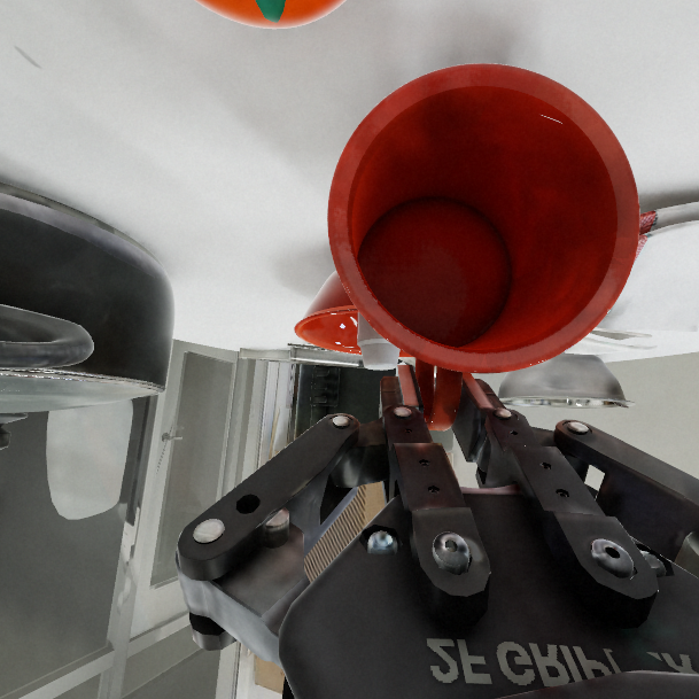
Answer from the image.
**Tell me how far into the scene the red mug @ (453, 253) sits, measured from the camera. Report lengths in inches. Reply in plain English.**
The z-distance from the camera to the red mug @ (453, 253) is 7.7 inches.

**In three-dimensional space, how far apart are the red mug @ (453, 253) and the spot at (583, 489) (inches)? Reply in plain English.**
The direct distance between the red mug @ (453, 253) and the spot at (583, 489) works out to 5.3 inches.

**Report the point-to-point distance between the spot at (318, 53) and the spot at (40, 272). Report lengths in inches. Reply in plain English.**
Measured point to point, the spot at (318, 53) and the spot at (40, 272) are 7.8 inches apart.

**Find the depth of the spot at (40, 272). Report lengths in inches. Reply in plain English.**
The range from the camera to the spot at (40, 272) is 9.1 inches.

**The spot at (654, 63) is how far from the camera (inches)? Reply in plain English.**
The estimated depth of the spot at (654, 63) from the camera is 5.5 inches.

**Are the camera and the spot at (583, 489) separated by more than 7 inches?**
no

**The spot at (665, 204) vs the spot at (318, 53): how much deeper into the scene is the first (inches)? Reply in plain English.**
The depth offset of the spot at (665, 204) relative to the spot at (318, 53) is 3.0 inches.

**What is the Euclidean distance between the spot at (139, 271) and the spot at (665, 204) (inches)? Reply in plain English.**
The spot at (139, 271) and the spot at (665, 204) are 13.3 inches apart.

